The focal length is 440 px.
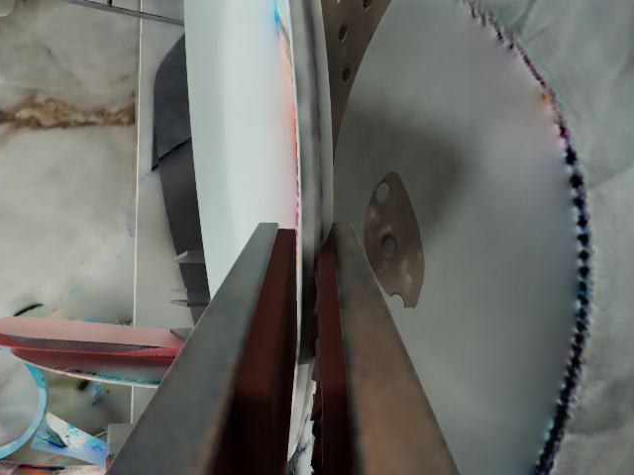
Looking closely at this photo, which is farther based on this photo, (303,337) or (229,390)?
(303,337)

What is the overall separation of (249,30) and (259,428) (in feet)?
0.441

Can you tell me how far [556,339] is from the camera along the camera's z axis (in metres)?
0.131

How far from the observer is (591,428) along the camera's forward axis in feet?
0.394

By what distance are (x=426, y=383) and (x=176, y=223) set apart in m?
0.362

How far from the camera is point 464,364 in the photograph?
0.164 metres

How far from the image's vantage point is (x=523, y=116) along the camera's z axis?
0.143 meters

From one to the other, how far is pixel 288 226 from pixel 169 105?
42.0cm

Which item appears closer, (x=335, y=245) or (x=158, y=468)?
(x=158, y=468)

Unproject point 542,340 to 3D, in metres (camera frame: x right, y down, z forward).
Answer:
(0.068, 0.031, 0.135)

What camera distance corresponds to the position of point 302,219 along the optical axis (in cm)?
6.2

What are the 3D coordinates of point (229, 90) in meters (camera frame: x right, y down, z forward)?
(-0.038, -0.064, 0.190)

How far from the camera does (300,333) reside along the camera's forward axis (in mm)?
69

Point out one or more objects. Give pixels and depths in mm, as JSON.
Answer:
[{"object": "brown perforated mat", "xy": [404, 258], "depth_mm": 196}, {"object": "thin red slab", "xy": [128, 335], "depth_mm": 307}]

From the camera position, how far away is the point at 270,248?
0.210ft

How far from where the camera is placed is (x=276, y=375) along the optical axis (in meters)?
0.040

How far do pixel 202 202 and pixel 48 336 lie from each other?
0.117 metres
